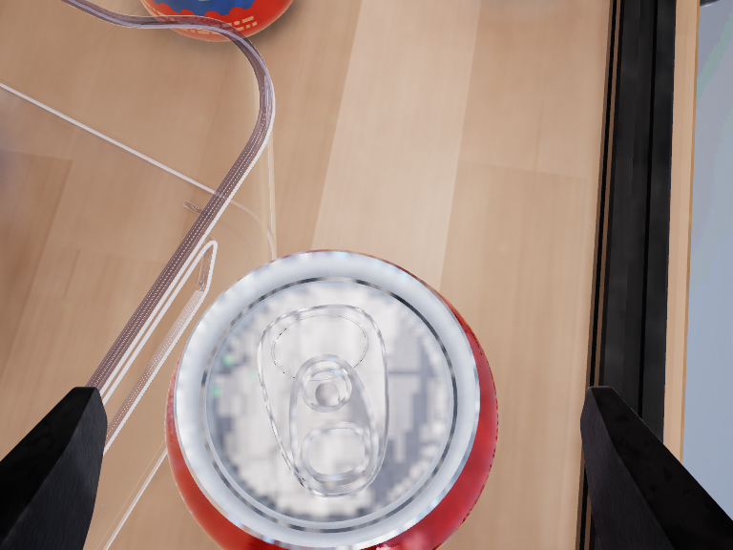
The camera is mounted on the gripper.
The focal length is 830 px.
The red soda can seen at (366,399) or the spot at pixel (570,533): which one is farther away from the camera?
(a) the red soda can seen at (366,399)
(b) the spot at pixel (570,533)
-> (b)
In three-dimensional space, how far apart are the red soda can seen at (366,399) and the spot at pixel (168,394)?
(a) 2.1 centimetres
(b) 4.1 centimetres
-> (b)
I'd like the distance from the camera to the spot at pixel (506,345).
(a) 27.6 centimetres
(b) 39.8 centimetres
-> (a)
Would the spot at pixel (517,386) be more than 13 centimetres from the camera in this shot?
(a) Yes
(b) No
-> (a)
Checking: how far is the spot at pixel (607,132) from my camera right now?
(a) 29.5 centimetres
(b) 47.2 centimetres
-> (a)
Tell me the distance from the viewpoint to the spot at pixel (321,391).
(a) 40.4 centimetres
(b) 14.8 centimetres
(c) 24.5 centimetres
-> (b)
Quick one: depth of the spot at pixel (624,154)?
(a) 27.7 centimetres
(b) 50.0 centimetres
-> (a)
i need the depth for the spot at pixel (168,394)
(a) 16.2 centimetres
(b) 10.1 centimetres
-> (a)
